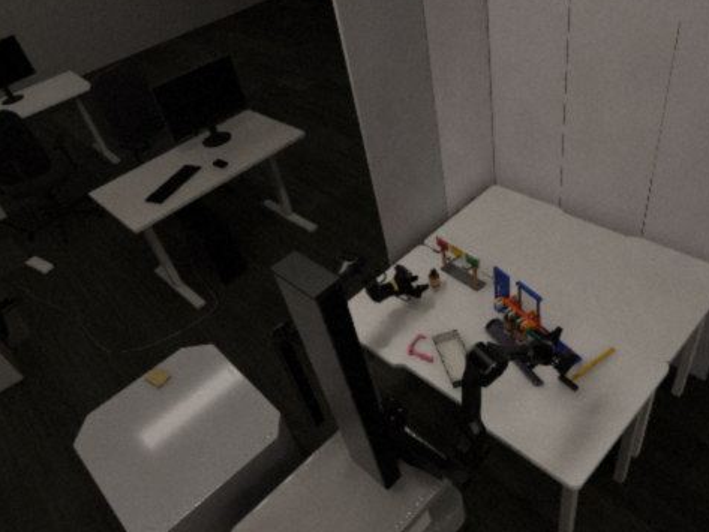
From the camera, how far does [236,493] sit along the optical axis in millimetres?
2262

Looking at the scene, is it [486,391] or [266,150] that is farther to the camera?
[266,150]

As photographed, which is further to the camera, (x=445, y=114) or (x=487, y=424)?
(x=445, y=114)

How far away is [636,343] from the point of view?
1.98 metres

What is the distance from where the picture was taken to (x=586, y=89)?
2250 millimetres

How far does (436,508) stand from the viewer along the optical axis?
204.9 centimetres

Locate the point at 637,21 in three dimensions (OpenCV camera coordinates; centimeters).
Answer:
(98.6, -84.8, 196.0)

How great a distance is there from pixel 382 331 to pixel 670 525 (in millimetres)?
1396

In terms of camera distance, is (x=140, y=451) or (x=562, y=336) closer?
(x=562, y=336)

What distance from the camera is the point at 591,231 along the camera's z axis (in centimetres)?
248.1

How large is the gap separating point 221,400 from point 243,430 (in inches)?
8.49

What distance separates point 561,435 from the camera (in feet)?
5.81

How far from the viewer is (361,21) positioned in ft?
6.62

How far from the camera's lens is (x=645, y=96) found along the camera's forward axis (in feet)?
6.83

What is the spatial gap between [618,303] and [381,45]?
1.32m

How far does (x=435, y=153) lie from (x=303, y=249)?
172.3 centimetres

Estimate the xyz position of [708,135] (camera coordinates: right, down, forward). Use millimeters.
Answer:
(1258, -463, 1974)

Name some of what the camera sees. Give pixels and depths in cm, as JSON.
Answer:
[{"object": "keyboard", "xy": [174, 183], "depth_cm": 354.8}, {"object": "board", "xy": [460, 273], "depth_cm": 243.5}]
